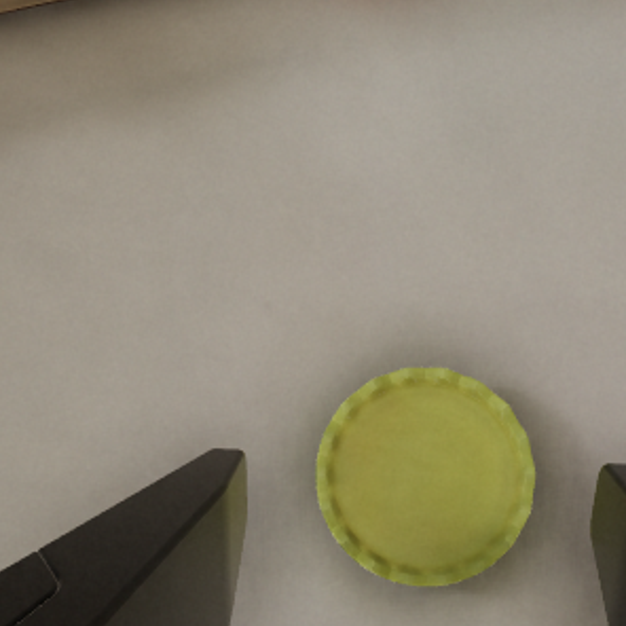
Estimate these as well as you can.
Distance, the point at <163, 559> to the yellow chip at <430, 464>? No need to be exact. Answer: 6 cm.
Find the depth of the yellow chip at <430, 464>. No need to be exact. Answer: 13 cm.
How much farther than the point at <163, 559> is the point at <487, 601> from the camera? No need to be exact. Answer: 5 cm.
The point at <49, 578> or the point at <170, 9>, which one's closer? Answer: The point at <49, 578>.
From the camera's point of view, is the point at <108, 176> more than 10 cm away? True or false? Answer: True.
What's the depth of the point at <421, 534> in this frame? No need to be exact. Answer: 12 cm.
